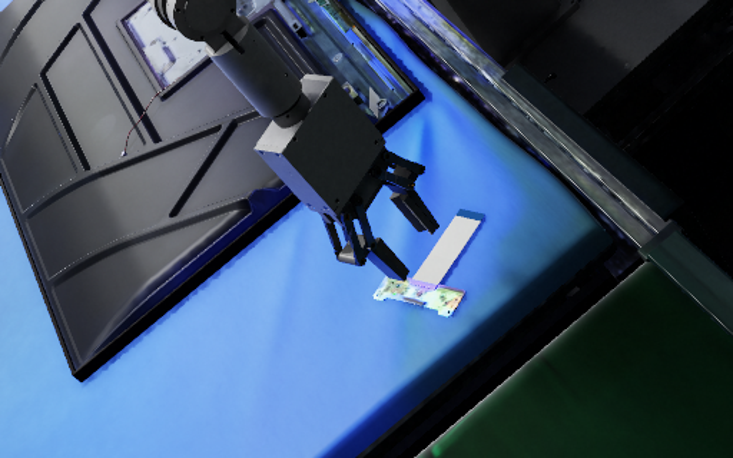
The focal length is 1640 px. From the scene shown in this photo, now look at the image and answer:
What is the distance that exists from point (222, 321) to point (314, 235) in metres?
0.14

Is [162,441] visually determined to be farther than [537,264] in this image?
Yes

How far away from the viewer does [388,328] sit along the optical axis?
1680 millimetres

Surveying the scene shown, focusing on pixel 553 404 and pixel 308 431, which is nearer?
pixel 553 404

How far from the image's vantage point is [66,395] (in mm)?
1916

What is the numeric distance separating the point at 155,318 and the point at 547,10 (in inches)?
35.26

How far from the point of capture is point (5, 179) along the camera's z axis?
228.8 cm

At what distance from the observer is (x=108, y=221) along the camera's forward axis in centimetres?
203.0

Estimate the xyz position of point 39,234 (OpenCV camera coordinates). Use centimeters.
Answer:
(-42.6, 0.7, 213.6)

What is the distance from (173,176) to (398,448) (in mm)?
544

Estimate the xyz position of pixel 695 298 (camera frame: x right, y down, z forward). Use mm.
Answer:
(301, 64, 1504)

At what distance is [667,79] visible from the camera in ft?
8.14

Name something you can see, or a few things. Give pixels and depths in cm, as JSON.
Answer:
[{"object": "circuit board", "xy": [444, 256], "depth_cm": 169.7}]

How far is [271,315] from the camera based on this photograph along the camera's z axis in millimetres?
1799

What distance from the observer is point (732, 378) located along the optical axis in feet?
4.69

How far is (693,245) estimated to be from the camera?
1.55 m

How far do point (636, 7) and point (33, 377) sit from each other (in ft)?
3.42

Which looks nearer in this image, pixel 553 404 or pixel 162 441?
pixel 553 404
